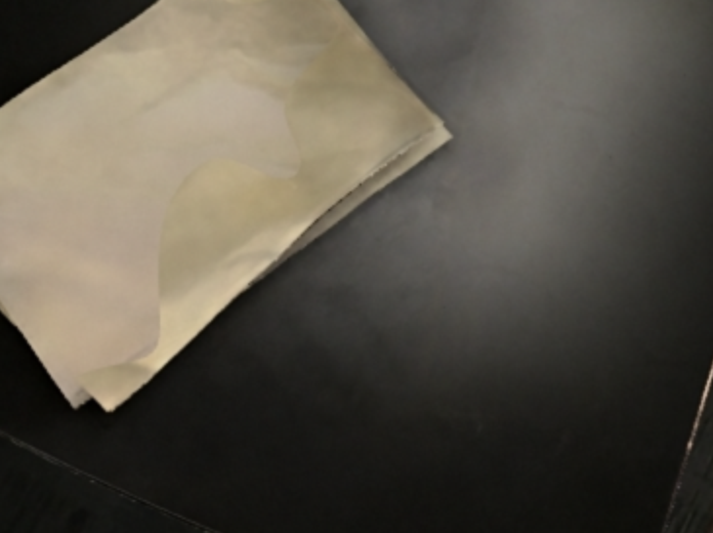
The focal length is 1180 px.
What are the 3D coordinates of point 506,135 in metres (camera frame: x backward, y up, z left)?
(-0.437, 0.048, -0.055)

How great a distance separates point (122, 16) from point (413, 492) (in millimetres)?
205

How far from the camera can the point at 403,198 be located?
16.86 inches

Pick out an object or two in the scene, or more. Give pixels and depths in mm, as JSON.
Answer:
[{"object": "beige napkin", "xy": [204, 268], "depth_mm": 407}]

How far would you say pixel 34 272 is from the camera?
40.5 centimetres

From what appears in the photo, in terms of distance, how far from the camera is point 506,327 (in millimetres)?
419

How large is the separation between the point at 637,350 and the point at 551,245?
48mm

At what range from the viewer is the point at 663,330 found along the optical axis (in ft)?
1.39

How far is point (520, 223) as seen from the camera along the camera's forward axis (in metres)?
0.43

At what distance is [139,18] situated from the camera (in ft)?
1.42

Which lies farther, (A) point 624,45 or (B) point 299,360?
(A) point 624,45

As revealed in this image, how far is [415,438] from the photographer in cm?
40.6

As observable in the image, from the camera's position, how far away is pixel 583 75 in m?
0.45

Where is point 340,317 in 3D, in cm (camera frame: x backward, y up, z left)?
(-41.5, -1.8, 0.6)

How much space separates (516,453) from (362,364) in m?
0.06

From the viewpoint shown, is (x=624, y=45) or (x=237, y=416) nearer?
(x=237, y=416)

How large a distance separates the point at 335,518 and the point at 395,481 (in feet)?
0.08
